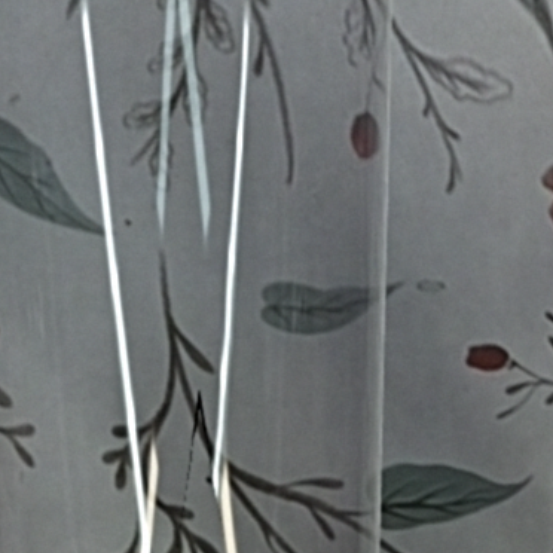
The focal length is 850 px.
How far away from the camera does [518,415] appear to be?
17.0 centimetres

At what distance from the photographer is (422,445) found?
0.17 m

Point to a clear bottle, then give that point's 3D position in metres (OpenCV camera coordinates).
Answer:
[244, 54], at (-0.004, -0.025, 0.096)

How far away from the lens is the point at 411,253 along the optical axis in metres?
0.16

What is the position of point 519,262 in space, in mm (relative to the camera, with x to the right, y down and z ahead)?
(47, -3, 164)

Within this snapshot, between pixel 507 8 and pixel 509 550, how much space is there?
108 millimetres

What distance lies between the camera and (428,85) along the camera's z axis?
15.7 cm

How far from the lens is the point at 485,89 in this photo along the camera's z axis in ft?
0.52

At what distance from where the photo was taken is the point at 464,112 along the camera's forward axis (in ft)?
0.52

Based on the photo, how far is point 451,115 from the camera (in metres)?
0.16

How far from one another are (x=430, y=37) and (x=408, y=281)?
1.81 inches

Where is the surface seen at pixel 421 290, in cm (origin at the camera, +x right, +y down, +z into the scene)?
(2.8, 0.3, 16.5)

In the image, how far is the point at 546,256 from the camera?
164mm
